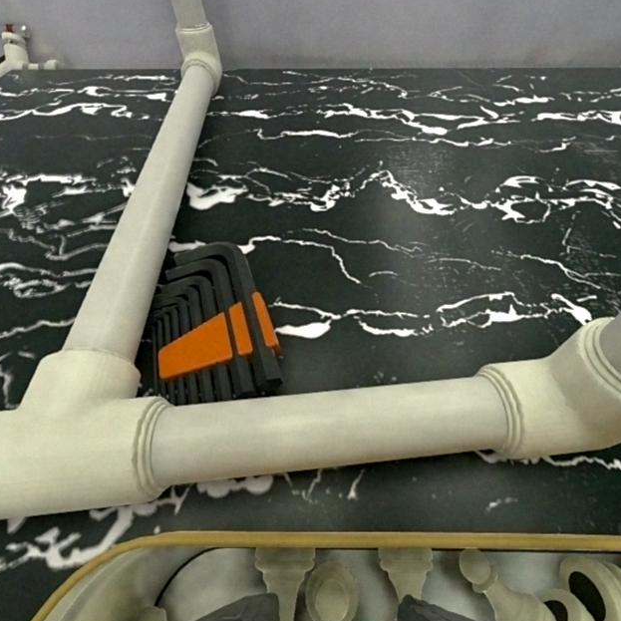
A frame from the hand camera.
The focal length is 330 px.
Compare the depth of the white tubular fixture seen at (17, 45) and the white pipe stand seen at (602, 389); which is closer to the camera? white pipe stand
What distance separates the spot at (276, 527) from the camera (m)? 0.118
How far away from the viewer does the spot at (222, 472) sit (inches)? 4.3
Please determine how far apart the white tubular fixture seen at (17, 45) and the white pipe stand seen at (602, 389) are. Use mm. 623
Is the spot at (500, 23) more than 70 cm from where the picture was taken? No.
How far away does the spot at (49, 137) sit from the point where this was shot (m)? 0.299
